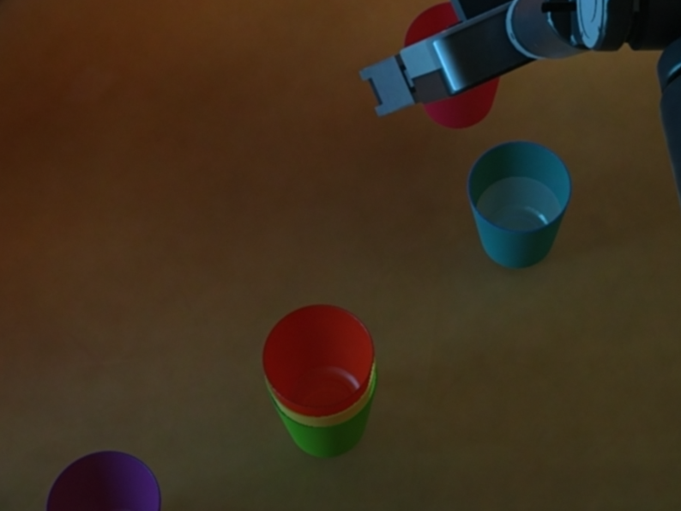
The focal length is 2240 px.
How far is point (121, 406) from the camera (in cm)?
166.1
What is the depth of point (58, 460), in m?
1.636
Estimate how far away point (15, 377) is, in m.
1.672
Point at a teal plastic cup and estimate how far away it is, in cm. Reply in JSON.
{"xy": [519, 197], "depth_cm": 172.3}
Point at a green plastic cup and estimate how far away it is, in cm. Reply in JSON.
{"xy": [333, 434], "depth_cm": 158.2}
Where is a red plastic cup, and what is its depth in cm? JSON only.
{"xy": [321, 376], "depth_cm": 163.7}
